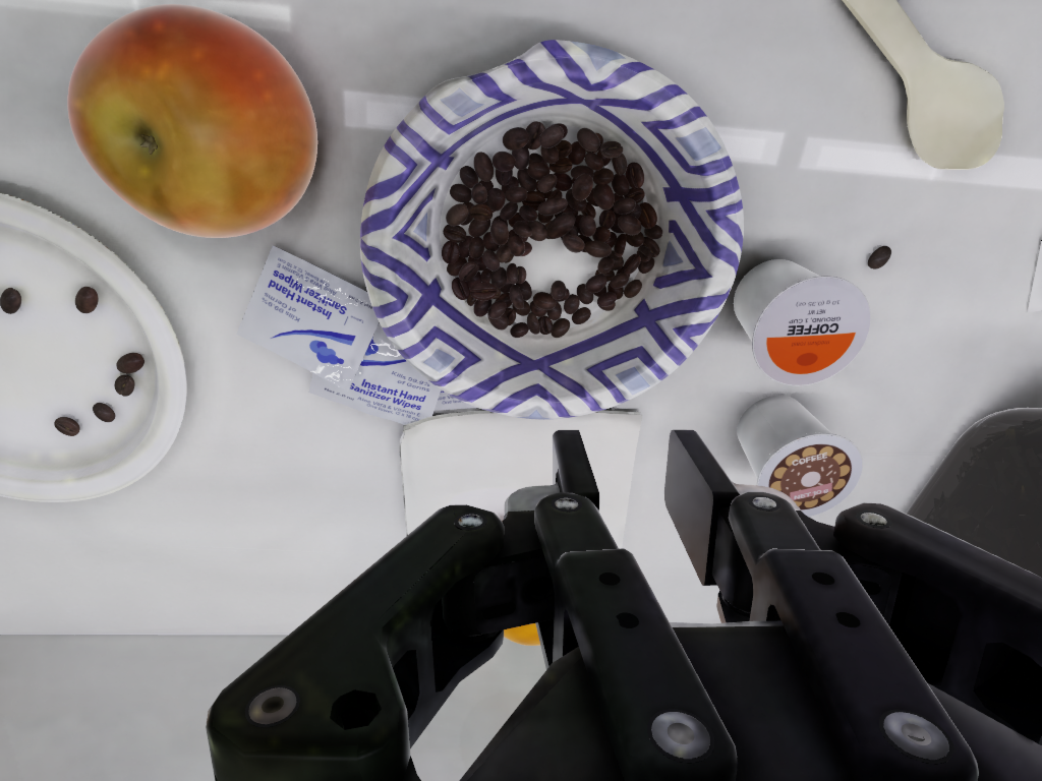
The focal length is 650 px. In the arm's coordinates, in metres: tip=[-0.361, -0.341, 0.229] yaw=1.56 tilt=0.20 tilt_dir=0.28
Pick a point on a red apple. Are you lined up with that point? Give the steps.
Red apple: pixel (153, 78)
Where the gripper would land: (553, 274)
Error right in the image ≈ -0.131 m
Error up in the image ≈ 0.084 m
Image right, in the arm's axes = (cos(yaw), sin(yaw)) = (cos(1.56), sin(1.56)) = (0.011, 1.000)
Image up, in the arm's axes = (-sin(yaw), cos(yaw)) = (-1.000, 0.011)
Move = error right × image right + error up × image up = -0.131 × (0.011, 1.000) + 0.084 × (-1.000, 0.011) = (-0.085, -0.130) m
Goal = tip + move = (-0.361, -0.341) + (-0.085, -0.130) = (-0.446, -0.471) m
Distance to move = √((-0.085)² + (-0.130)²) = 0.155 m
Lined up (within 0.02 m)? 0.155 ≥ 0.02, so no
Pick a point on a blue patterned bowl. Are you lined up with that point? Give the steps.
Blue patterned bowl: pixel (568, 352)
Where the gripper would land: (553, 274)
Error right in the image ≈ 0.006 m
Error up in the image ≈ -0.035 m
Image right, in the arm's axes = (cos(yaw), sin(yaw)) = (cos(1.56), sin(1.56)) = (0.011, 1.000)
Image up, in the arm's axes = (-sin(yaw), cos(yaw)) = (-1.000, 0.011)
Move = error right × image right + error up × image up = 0.006 × (0.011, 1.000) + (-0.035) × (-1.000, 0.011) = (0.035, 0.006) m
Goal = tip + move = (-0.361, -0.341) + (0.035, 0.006) = (-0.326, -0.335) m
Distance to move = √(0.035² + 0.006²) = 0.036 m
Lined up (within 0.02 m)? 0.036 ≥ 0.02, so no
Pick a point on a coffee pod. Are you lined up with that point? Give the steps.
Coffee pod: pixel (825, 469)
Where the gripper would land: (553, 274)
Error right in the image ≈ 0.127 m
Error up in the image ≈ -0.081 m
Image right, in the arm's axes = (cos(yaw), sin(yaw)) = (cos(1.56), sin(1.56)) = (0.011, 1.000)
Image up, in the arm's axes = (-sin(yaw), cos(yaw)) = (-1.000, 0.011)
Move = error right × image right + error up × image up = 0.127 × (0.011, 1.000) + (-0.081) × (-1.000, 0.011) = (0.082, 0.126) m
Goal = tip + move = (-0.361, -0.341) + (0.082, 0.126) = (-0.279, -0.215) m
Distance to move = √(0.082² + 0.126²) = 0.150 m
Lined up (within 0.02 m)? 0.150 ≥ 0.02, so no
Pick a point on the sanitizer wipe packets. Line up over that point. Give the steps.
Sanitizer wipe packets: pixel (324, 337)
Where the gripper would land: (553, 274)
Error right in the image ≈ -0.107 m
Error up in the image ≈ -0.028 m
Image right, in the arm's axes = (cos(yaw), sin(yaw)) = (cos(1.56), sin(1.56)) = (0.011, 1.000)
Image up, in the arm's axes = (-sin(yaw), cos(yaw)) = (-1.000, 0.011)
Move = error right × image right + error up × image up = -0.107 × (0.011, 1.000) + (-0.028) × (-1.000, 0.011) = (0.027, -0.107) m
Goal = tip + move = (-0.361, -0.341) + (0.027, -0.107) = (-0.334, -0.448) m
Distance to move = √(0.027² + (-0.107)²) = 0.110 m
Lined up before the move (within 0.02 m)? 0.110 ≥ 0.02, so no
